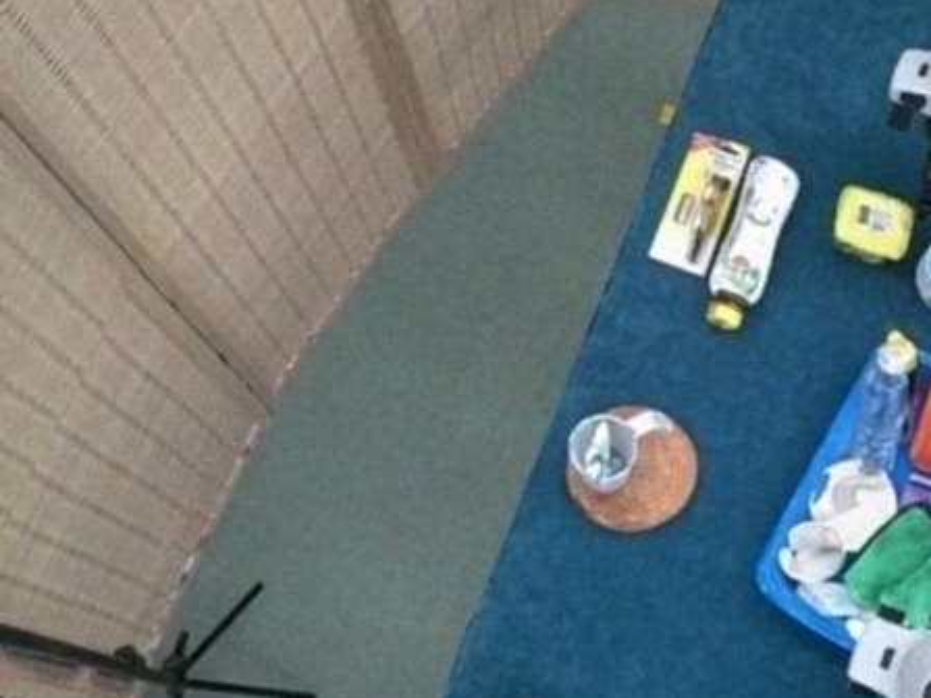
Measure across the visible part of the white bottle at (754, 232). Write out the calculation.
True size: about 19.4 cm
Edge pixels: (729, 303), (779, 162)
Size in the image = sqrt((779 - 729)^2 + (303 - 162)^2) = 150 px
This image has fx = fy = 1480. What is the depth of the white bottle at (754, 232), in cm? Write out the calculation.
Depth = focal length * true size / size in the image = 1480 * 19.4 / 150 = 191.4 cm
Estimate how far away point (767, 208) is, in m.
1.860
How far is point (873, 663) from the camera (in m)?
1.400
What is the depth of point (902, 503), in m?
1.801
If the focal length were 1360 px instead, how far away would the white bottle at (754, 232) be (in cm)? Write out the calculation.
Depth = focal length * true size / size in the image = 1360 * 19.4 / 150 = 175.9 cm
